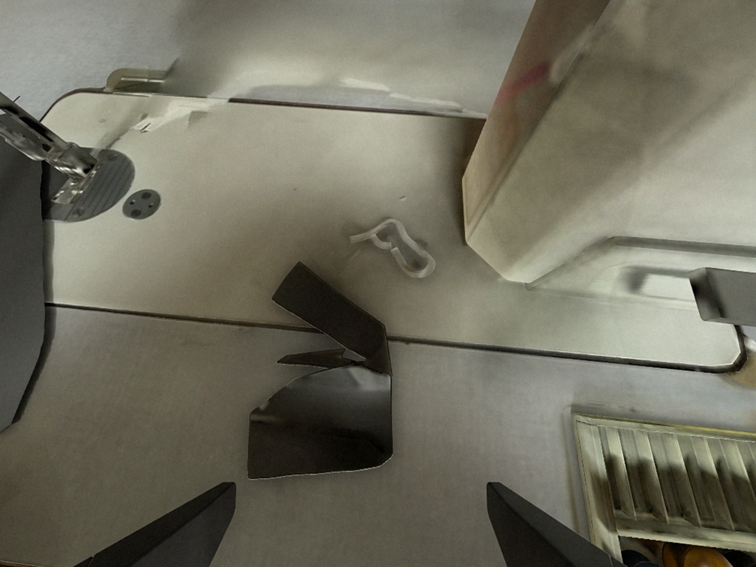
Prompt: Shift the hand to face the bent white strand @ (401,232): how much over and up or down?
Response: right: 2.1 cm; up: 11.1 cm

Prompt: How far is the dark fabric scrap @ (294,437) displaced sideways from the gripper fingers?
Response: left: 3.6 cm

Prompt: For the fingertips to meet the spot at pixel (689,347), what sideways, vertical and forward/back shift is required?
Response: right: 18.3 cm; up: 4.1 cm; forward: 5.6 cm

Prompt: up or down, gripper frame, gripper line to the spot at pixel (223,167), how far
Response: up: 16.8 cm

Prompt: Along the direction of approach, how far does the bent white strand @ (401,232) lie ahead of the tips?
Response: 7.3 cm

Prompt: Left or right: which way must the jaws travel to line up with the spot at pixel (223,167)?
Response: left

Prompt: Give the lateral move that would center the gripper on the spot at pixel (651,560).
Response: right: 12.4 cm

